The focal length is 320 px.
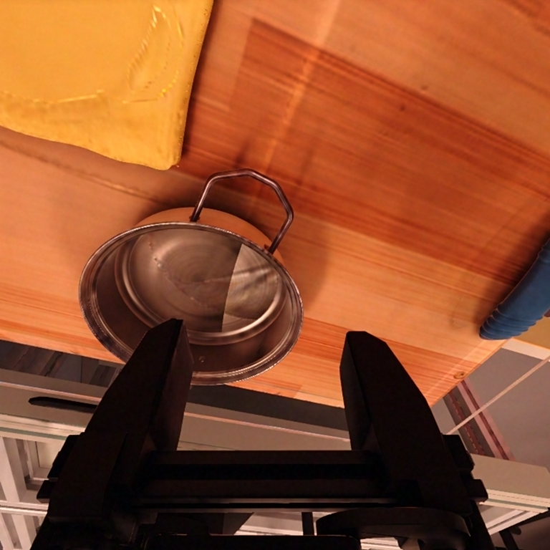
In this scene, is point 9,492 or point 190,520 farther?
point 9,492

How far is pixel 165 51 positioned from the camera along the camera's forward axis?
10.5 centimetres

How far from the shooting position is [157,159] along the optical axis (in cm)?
12.5

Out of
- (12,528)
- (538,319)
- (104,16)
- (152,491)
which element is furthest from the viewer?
(12,528)

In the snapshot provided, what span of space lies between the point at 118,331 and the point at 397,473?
142 mm

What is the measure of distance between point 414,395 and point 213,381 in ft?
0.396

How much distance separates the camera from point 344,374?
10.7 cm

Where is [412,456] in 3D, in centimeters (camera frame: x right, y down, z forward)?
(3.0, 4.0, 7.0)

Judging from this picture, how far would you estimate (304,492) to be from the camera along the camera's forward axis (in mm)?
71

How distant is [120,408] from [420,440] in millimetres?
71

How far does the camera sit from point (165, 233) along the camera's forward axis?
15.3 centimetres

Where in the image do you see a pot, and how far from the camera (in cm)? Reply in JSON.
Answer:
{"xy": [143, 274], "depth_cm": 16.7}

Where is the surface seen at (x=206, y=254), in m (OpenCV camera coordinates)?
(-0.034, -0.010, 0.160)

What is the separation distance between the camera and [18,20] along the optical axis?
10.2cm

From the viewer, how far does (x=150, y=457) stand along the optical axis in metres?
0.077

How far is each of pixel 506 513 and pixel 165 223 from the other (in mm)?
550

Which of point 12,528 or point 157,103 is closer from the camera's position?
point 157,103

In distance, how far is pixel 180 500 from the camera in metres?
0.071
